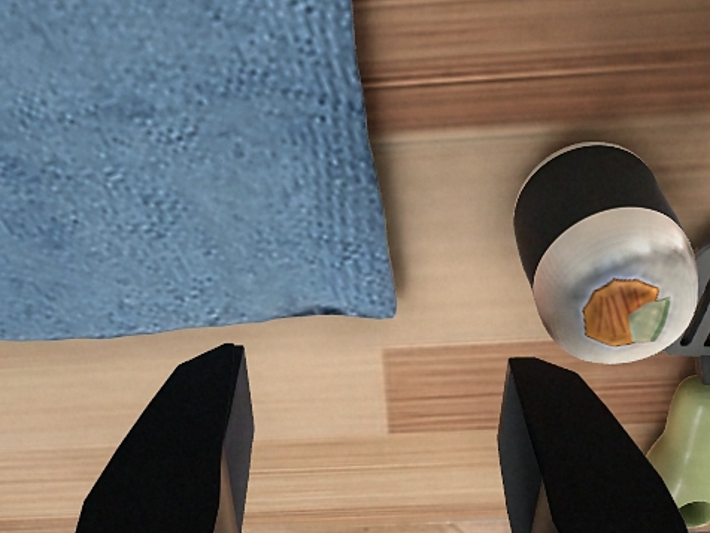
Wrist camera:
depth to the surface at [683, 317] (mm) = 136
distance camera to the surface at [548, 208] (mm) = 146
camera range to the surface at [151, 48] (mm) = 145
the surface at [601, 438] observed depth (mm) = 104
the surface at [26, 326]/the surface at [512, 381] closer to camera = surface at [512, 381]
depth to the surface at [671, 320] (mm) = 136
